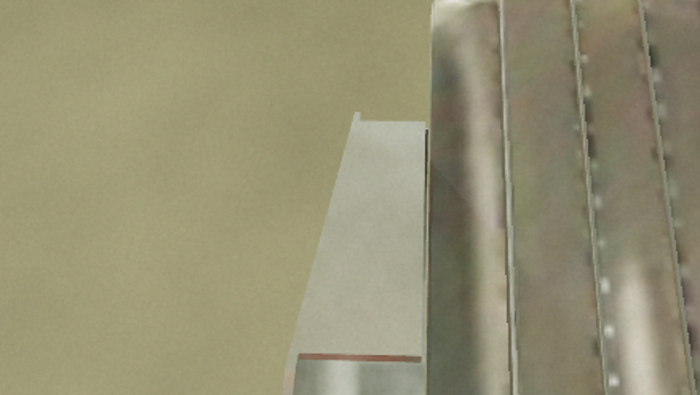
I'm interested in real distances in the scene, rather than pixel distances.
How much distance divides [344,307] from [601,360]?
0.053 meters

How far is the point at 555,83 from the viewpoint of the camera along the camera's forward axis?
189 millimetres

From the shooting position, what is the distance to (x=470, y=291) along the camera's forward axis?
6.56 inches

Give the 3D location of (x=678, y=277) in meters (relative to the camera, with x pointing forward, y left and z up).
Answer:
(0.171, -0.049, -0.012)

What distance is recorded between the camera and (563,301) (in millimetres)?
165

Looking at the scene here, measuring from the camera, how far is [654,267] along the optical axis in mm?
169

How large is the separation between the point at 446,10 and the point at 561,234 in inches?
1.99

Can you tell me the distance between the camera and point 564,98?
18.7 cm

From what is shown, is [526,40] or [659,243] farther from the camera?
[526,40]

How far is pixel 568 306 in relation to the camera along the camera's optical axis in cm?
16.4

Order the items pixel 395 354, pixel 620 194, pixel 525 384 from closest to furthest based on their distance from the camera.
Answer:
pixel 395 354 → pixel 525 384 → pixel 620 194

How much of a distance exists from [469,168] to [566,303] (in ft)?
0.092

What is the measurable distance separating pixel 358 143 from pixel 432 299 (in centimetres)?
3.4

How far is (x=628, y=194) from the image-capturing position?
0.178 m

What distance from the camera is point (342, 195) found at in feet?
0.527

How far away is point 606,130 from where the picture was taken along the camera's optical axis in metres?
0.185

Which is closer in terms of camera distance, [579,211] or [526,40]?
[579,211]

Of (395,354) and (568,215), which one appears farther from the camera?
(568,215)

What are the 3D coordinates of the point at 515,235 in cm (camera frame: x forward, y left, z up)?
(17.2, -2.5, -0.6)

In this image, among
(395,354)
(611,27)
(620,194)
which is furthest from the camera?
(611,27)

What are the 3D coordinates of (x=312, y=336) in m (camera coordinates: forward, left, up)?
(0.115, 0.004, -0.014)

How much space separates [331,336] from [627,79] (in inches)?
3.79
